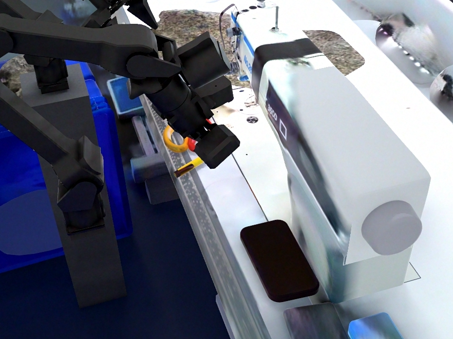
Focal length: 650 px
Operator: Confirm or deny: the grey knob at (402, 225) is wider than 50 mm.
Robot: Yes
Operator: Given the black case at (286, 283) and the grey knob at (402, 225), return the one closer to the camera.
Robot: The grey knob
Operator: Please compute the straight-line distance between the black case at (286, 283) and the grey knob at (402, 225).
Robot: Roughly 227 mm
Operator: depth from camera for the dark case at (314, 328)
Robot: Roughly 944 mm
